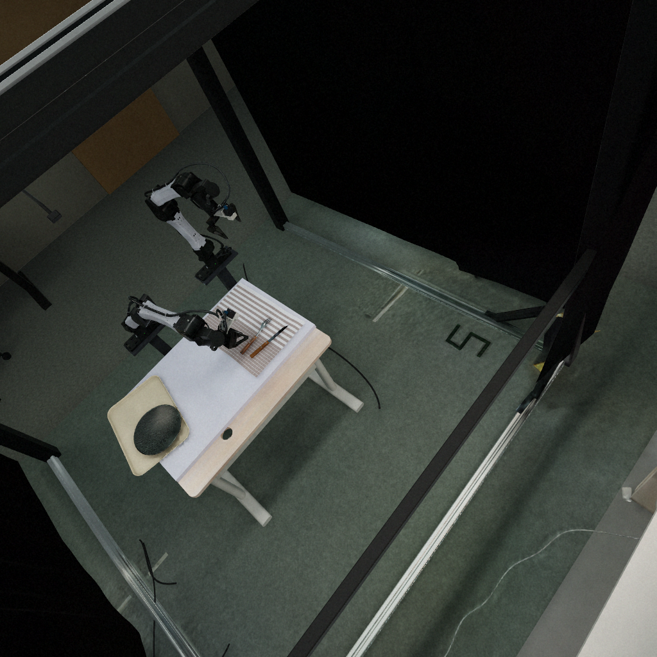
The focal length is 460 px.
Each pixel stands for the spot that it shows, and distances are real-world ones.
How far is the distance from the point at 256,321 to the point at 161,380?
0.478m

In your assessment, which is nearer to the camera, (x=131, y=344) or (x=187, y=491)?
(x=187, y=491)

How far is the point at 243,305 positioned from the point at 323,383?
688mm

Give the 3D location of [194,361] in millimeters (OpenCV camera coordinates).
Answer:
(-577, 143, 1992)

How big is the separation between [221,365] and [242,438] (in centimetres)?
34.6

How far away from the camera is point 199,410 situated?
1.847 m

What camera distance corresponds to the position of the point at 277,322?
77.63 inches

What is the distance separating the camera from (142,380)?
2.019 m

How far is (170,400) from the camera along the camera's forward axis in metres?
1.914

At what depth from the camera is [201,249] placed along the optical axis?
2108 mm

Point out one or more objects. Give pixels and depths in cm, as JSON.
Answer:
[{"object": "black textured plate", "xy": [166, 418], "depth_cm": 185.7}]

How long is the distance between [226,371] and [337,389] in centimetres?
74.3

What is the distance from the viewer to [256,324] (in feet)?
6.565

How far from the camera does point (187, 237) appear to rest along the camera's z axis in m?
2.067

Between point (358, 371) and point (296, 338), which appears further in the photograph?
point (358, 371)

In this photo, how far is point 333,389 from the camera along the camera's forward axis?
2.450 meters

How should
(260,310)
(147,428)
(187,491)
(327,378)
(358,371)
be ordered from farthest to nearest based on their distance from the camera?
(358,371) > (327,378) > (260,310) > (147,428) > (187,491)

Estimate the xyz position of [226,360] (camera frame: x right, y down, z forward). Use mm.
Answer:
(-431, 134, 1946)
